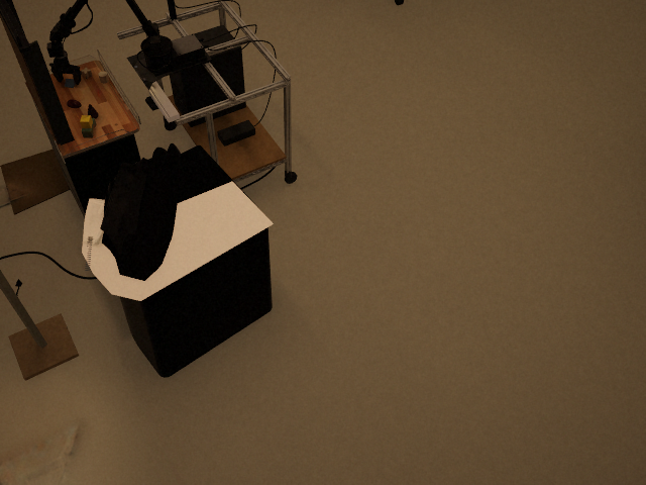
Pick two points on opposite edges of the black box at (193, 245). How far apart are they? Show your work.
True size: about 47.9 cm
Edges: (117, 295), (256, 205)
Apparent size = sqrt((256 - 117)^2 + (295 - 205)^2) = 166 px
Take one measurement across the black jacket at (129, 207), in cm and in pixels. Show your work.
True size: about 21.8 cm
Edges: (104, 204), (175, 214)
Apparent size = sqrt((175 - 104)^2 + (214 - 204)^2) = 72 px
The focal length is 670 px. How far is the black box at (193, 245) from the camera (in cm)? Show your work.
Distance from the camera = focal length * true size / apparent size = 670 * 47.9 / 166 = 193.3 cm
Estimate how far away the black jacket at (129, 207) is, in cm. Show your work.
Distance from the camera = focal length * true size / apparent size = 670 * 21.8 / 72 = 202.9 cm
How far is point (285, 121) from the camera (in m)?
2.45
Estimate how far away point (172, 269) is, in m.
1.86
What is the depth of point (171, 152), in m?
2.09
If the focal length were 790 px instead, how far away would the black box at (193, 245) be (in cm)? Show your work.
Distance from the camera = focal length * true size / apparent size = 790 * 47.9 / 166 = 228.0 cm
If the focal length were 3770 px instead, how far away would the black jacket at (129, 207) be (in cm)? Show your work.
Distance from the camera = focal length * true size / apparent size = 3770 * 21.8 / 72 = 1141.5 cm
